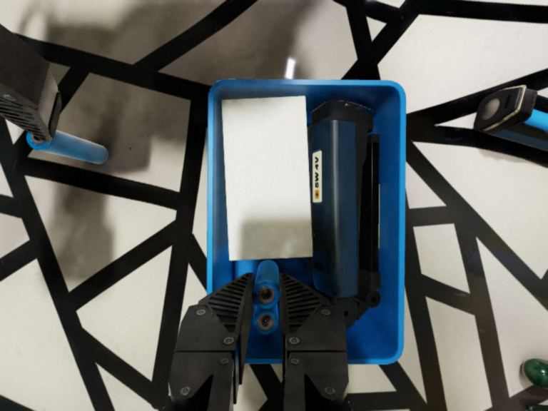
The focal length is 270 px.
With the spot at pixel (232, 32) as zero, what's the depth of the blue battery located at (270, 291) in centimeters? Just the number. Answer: -8.7
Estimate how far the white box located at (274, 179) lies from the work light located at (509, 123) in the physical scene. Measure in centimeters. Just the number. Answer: 21.3
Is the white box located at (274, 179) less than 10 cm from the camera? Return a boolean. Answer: False
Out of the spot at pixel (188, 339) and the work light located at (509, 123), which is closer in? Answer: spot at pixel (188, 339)
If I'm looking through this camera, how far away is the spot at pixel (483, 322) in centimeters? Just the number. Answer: 26.0
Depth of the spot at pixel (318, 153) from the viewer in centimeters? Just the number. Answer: 19.7
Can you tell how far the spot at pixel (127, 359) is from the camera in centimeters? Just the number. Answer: 26.0
